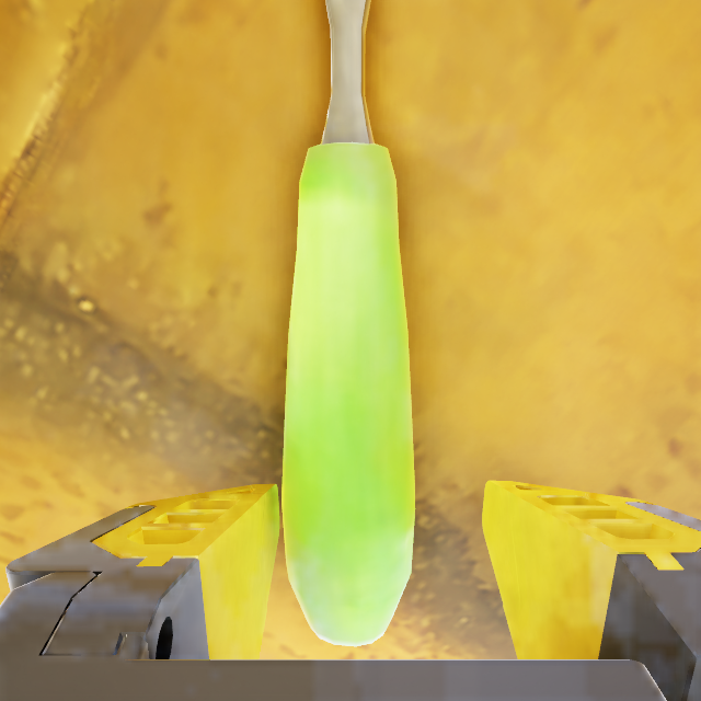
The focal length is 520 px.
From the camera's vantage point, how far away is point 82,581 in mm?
64

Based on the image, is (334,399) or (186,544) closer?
(186,544)

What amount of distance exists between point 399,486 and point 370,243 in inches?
2.18

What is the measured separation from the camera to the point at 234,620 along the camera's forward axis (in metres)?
0.093

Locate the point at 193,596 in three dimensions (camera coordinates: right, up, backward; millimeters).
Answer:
(-21, -33, -70)

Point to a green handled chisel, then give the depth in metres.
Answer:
[331,513], 0.118 metres

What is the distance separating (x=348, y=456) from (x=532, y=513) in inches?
1.54

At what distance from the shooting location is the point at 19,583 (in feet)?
0.221

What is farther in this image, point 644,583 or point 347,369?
point 347,369

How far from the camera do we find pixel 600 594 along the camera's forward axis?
7.8cm

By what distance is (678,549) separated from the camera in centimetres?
7.4

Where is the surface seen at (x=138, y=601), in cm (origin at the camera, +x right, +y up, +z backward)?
(-2.4, -2.8, -5.8)

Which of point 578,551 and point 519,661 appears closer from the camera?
point 519,661

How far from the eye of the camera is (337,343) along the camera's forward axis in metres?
0.108

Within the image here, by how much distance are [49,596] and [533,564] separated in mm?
84

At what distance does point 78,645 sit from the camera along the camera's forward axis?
2.09 inches

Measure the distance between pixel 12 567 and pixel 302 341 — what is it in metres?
0.062

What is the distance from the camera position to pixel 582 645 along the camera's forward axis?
84 millimetres
